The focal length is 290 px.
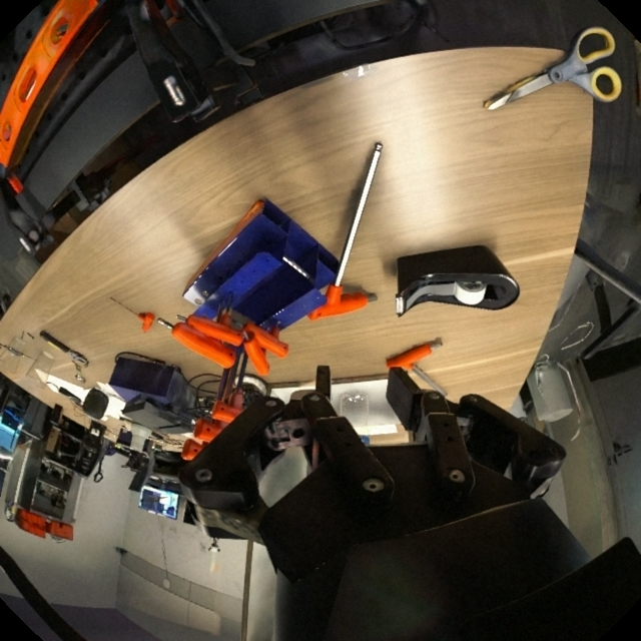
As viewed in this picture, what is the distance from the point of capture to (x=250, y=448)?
0.093 metres

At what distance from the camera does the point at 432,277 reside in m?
0.325

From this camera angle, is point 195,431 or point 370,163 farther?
point 195,431

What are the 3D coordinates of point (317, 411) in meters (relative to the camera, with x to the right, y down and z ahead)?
(-0.001, 0.036, 0.112)

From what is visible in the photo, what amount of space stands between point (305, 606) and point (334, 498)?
39 millimetres

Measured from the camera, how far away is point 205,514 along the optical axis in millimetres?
69

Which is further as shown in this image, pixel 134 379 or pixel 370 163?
pixel 134 379

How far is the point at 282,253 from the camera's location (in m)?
0.285

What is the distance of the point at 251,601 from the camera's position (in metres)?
0.352

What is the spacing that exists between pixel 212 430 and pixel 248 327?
0.126m

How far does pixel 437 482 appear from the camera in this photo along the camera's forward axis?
70mm

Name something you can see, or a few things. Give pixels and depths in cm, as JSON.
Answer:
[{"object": "orange hex key", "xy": [342, 303], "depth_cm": 36.8}, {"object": "black tape dispenser", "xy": [469, 288], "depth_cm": 31.5}, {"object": "rounded black speaker", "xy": [98, 403], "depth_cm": 80.4}, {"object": "yellow handled scissors", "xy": [513, 96], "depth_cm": 17.8}]

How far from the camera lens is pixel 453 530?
1.34 inches

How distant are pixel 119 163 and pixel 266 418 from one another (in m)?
0.410

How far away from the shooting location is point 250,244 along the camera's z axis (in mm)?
316

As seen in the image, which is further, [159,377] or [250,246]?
[159,377]

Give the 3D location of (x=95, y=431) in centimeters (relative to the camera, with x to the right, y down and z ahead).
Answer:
(-127.3, 62.6, 122.5)

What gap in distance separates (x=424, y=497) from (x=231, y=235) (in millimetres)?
325
